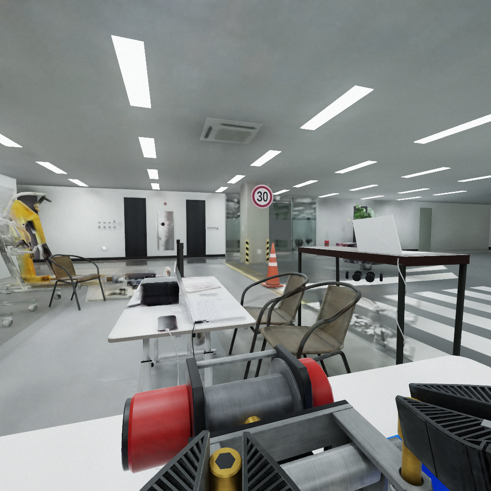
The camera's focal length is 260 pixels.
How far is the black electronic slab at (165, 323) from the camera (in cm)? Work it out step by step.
True size ≈ 7.7 cm
Edges: (157, 324), (176, 322)
Apparent size = √((176 - 157)² + (324 - 322)²) = 19 px
Distance = focal length · true size / apparent size = 260 · 7.7 / 19 = 105.4 cm
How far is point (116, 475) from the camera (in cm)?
35.8
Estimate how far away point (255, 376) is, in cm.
182.1
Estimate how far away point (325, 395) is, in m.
0.269
